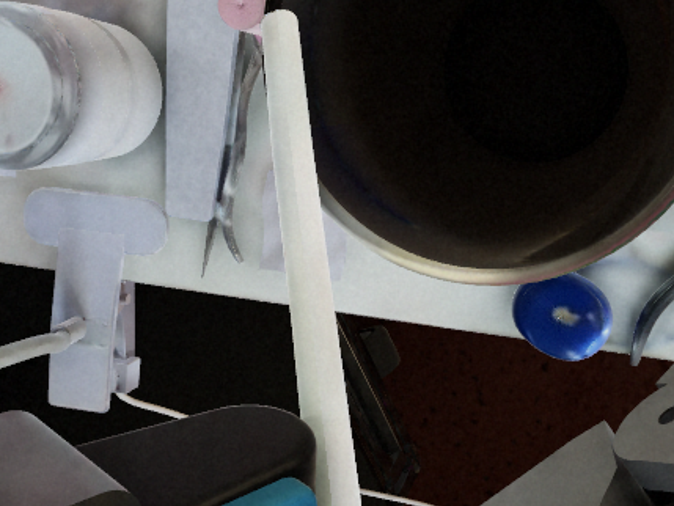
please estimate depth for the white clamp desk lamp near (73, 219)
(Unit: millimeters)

Depth: 402mm.

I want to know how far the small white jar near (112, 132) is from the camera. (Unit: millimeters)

I'd say 352mm.

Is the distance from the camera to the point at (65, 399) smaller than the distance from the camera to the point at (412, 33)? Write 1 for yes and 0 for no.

0

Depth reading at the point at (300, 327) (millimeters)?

131mm or so.

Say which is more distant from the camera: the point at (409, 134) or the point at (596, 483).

Looks like the point at (409, 134).

